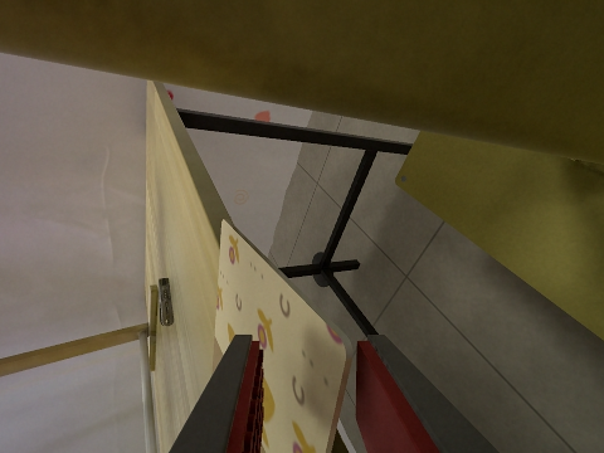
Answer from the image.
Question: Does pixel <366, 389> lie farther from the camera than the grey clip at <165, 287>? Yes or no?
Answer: no

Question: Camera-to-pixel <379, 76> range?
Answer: approximately 85 mm

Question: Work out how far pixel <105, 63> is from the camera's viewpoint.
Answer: approximately 60 mm

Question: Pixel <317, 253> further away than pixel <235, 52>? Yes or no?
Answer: yes

